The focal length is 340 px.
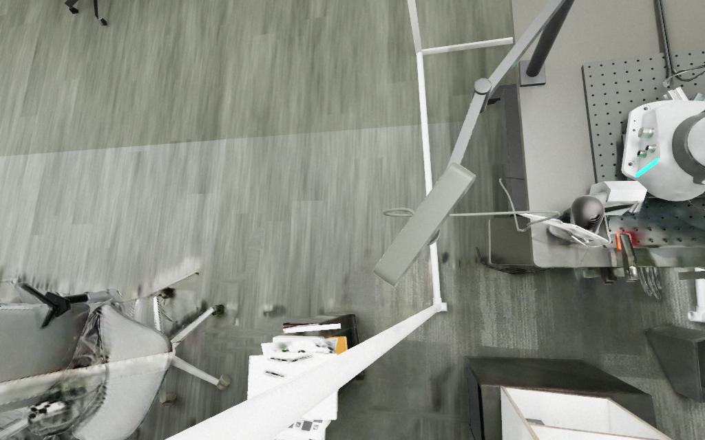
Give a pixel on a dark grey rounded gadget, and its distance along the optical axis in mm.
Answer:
[588, 225], 645 mm

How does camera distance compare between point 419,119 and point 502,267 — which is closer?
point 502,267

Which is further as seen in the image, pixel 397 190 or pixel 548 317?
pixel 397 190

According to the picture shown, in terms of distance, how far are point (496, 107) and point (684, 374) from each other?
4.495ft

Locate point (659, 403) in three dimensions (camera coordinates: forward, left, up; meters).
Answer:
(1.394, -1.263, -0.757)

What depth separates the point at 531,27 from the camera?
58.8cm

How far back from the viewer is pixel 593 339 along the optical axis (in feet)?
4.885

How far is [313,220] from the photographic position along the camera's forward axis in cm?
190.4

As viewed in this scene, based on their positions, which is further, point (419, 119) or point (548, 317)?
point (419, 119)

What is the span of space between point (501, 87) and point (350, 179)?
88.8 cm

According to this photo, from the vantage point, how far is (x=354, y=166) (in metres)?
1.905

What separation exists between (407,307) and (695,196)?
1193mm

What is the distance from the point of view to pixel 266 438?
23.6cm

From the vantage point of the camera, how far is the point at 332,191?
6.266 feet

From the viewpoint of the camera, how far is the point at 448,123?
1823mm

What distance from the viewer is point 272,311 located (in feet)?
6.114

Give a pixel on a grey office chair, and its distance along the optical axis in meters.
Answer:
(129, 358), 1.467 meters

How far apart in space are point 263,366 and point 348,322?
621 millimetres

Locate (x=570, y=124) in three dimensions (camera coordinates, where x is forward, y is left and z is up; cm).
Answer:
(83.0, -53.3, 23.5)
